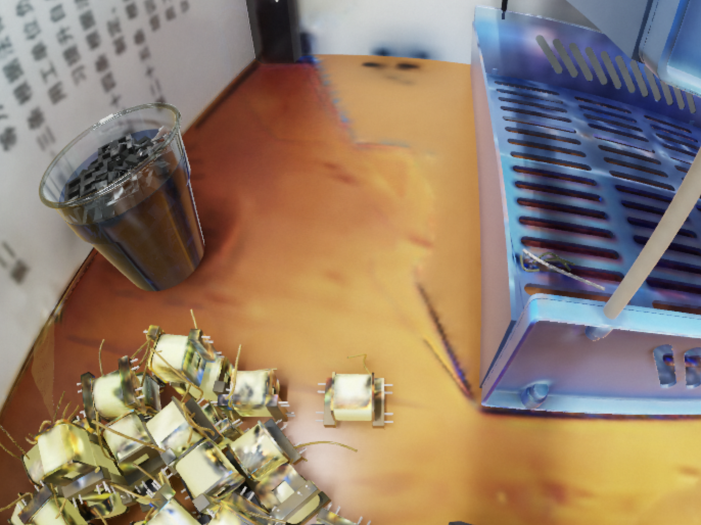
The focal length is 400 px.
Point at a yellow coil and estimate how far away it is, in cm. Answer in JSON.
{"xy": [338, 395], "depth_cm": 12.0}
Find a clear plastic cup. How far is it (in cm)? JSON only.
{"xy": [167, 254], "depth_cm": 14.5}
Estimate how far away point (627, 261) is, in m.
0.163
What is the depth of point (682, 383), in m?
0.112
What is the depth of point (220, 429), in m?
0.113
